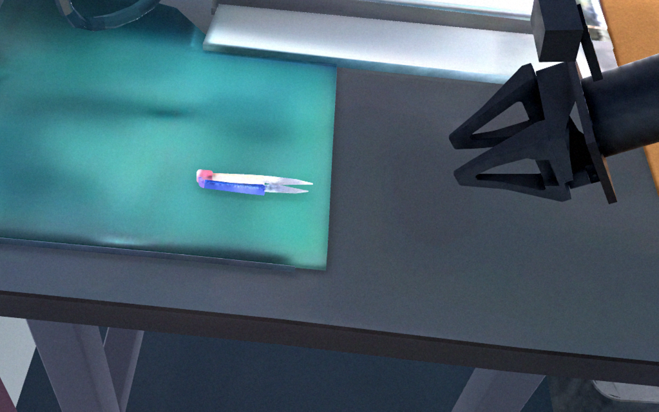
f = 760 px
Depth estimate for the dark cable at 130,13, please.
It's 746 millimeters away.
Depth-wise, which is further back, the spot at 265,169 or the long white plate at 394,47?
My answer is the long white plate at 394,47.
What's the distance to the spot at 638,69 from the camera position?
494 millimeters from the camera.
